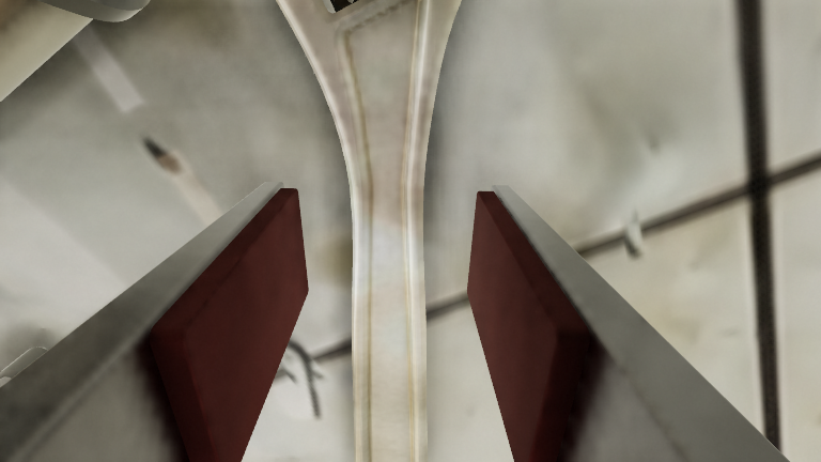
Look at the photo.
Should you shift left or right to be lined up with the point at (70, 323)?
Left.
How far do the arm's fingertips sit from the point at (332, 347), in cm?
Roughly 4.7 centimeters.
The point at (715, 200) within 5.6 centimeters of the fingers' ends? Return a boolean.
False
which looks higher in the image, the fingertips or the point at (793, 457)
The fingertips.
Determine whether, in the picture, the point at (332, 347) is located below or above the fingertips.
Below.
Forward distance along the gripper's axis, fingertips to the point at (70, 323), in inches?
Roughly 0.6 inches.
